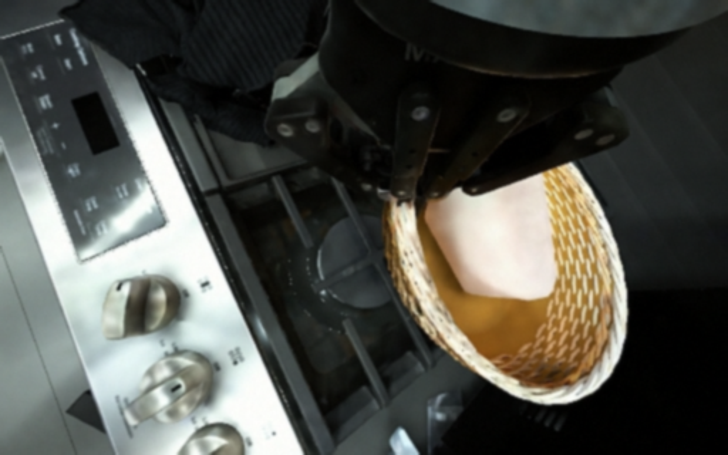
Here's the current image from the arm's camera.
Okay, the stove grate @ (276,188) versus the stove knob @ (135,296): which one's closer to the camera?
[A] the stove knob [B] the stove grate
A
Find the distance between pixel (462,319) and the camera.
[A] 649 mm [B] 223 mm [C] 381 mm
B
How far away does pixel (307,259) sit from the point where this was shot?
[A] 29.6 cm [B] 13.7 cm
A
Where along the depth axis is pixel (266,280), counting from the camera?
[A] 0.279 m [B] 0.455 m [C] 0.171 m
A
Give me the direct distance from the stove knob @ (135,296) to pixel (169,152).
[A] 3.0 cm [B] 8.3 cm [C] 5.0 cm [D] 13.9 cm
D
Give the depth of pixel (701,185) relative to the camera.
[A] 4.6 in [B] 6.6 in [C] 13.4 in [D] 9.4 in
C
